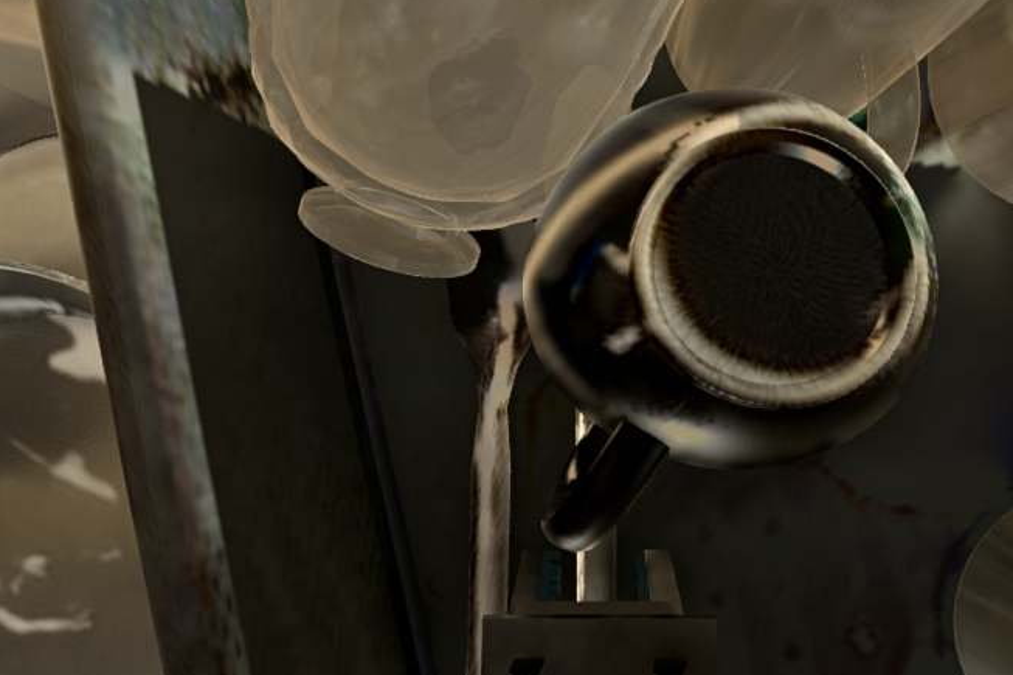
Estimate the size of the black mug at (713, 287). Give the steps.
Real span ≈ 7.6 cm
Endpoints: (540, 359), (918, 203)
Span in pixels = √((918 − 540)² + (359 − 203)²) = 409 px
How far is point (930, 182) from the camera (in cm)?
18.7
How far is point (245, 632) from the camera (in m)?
0.122
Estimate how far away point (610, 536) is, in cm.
18.4
